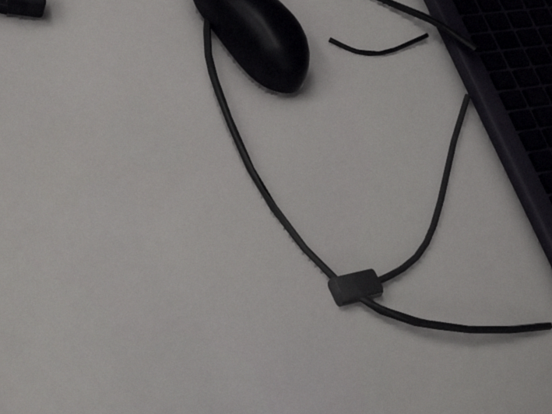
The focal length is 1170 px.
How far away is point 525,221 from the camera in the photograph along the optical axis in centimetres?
90.5

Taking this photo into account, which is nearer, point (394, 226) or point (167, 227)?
point (167, 227)

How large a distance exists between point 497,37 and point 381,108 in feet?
0.45

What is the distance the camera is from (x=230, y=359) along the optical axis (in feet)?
2.45

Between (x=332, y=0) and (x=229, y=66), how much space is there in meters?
0.13

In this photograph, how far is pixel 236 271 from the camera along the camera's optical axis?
0.79m

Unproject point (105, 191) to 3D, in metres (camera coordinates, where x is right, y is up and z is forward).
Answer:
(-0.114, 0.010, 0.782)

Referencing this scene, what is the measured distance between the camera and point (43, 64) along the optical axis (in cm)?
82.0

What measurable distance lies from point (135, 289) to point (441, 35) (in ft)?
1.24

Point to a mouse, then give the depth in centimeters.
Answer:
[256, 47], 86.2 centimeters

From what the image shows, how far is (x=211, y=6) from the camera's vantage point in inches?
34.70

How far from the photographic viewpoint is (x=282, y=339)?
30.29 inches

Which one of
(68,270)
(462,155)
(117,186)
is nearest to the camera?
(68,270)

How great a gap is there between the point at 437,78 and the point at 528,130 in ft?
0.27

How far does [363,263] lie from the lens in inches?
32.57

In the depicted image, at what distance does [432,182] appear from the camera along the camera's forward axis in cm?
89.2

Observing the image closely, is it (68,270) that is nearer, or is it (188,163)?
(68,270)

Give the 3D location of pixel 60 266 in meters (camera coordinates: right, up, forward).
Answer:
(-0.137, -0.038, 0.739)
